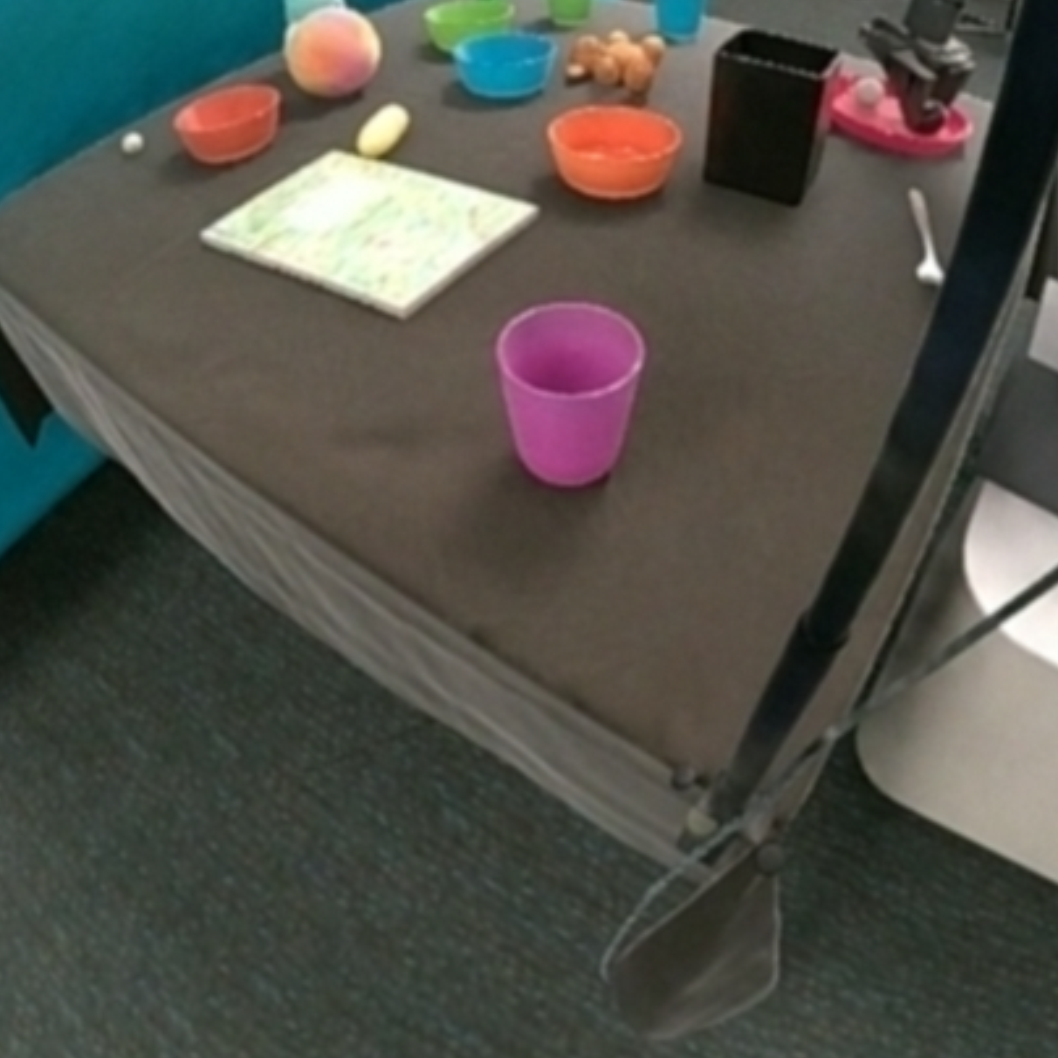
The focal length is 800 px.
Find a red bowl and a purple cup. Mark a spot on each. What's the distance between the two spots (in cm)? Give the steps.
Red bowl: pixel (242, 108), depth ≈ 78.9 cm
Purple cup: pixel (551, 404), depth ≈ 39.2 cm
Gap across the image ≈ 51.7 cm
Depth gap = 78.9 − 39.2 = 39.7 cm
Distance = √(gap across the image² + depth gap²) = √(51.7² + 39.7²) = 65.2 cm
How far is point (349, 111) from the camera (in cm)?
81.9
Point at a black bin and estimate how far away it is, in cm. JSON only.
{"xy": [763, 153], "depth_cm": 64.3}
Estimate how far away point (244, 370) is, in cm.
52.8
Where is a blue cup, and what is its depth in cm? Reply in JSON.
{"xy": [674, 3], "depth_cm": 93.0}
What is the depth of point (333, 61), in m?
0.783
